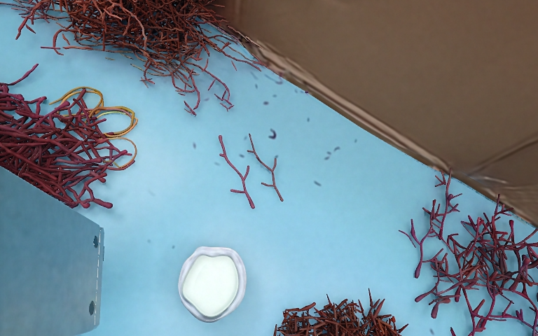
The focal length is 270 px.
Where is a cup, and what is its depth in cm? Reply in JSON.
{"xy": [211, 296], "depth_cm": 22.2}
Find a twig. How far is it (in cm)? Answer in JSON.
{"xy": [449, 198], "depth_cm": 32.9}
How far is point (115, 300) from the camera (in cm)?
23.5
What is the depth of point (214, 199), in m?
0.287
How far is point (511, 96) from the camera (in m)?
0.257
